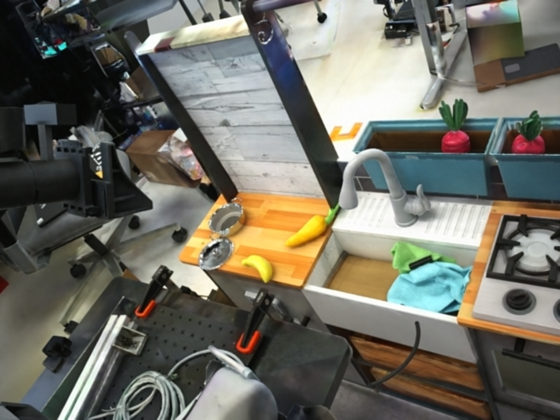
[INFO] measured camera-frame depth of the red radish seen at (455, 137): 892 mm
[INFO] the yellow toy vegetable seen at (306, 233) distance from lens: 1085 mm
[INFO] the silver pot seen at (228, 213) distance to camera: 1292 mm
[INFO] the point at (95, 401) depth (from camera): 823 mm
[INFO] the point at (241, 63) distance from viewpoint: 956 mm
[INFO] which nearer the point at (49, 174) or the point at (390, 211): the point at (49, 174)
